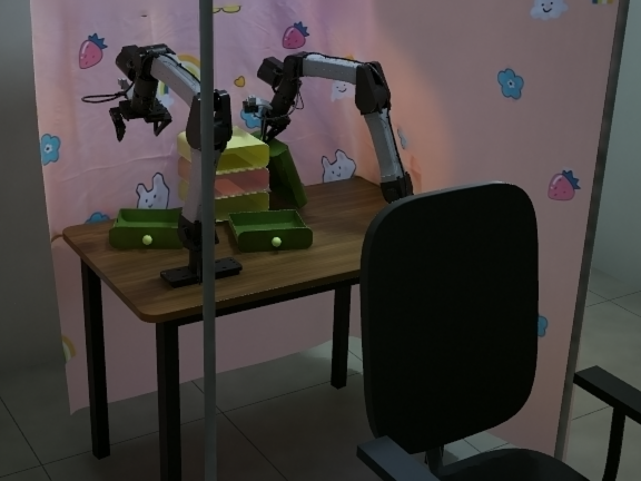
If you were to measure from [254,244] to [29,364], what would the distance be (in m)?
1.29

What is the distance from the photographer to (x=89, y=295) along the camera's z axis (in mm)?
2858

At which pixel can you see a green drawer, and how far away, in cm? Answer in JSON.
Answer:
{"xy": [283, 185], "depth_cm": 312.2}

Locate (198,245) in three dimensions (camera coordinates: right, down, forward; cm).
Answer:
(-29.8, 1.2, 248.4)

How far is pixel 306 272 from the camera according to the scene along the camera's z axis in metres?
2.59

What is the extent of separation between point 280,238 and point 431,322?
0.70 meters

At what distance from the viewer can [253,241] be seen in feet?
8.80

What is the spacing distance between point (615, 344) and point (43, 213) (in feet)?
7.10

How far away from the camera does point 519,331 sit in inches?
88.52

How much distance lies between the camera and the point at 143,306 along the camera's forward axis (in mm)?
2375

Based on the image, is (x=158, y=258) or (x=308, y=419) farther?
(x=308, y=419)

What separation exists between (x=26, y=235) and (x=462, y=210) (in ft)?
5.99

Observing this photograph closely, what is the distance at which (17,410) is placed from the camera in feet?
10.84

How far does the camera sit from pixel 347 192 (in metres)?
3.16

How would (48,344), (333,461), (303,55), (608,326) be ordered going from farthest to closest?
(608,326), (48,344), (333,461), (303,55)

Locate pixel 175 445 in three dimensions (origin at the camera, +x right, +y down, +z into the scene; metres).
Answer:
(-0.362, 0.512, 2.527)

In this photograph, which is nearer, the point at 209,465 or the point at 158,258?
the point at 209,465

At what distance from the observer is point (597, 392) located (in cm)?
219.3
